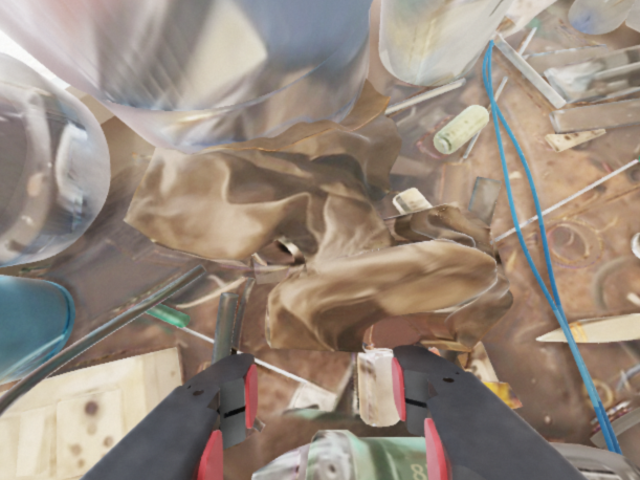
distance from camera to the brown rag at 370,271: 17.0 cm.
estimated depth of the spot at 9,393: 17.5 cm.
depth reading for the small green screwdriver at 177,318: 24.2 cm.
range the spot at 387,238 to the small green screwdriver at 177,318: 20.6 cm.
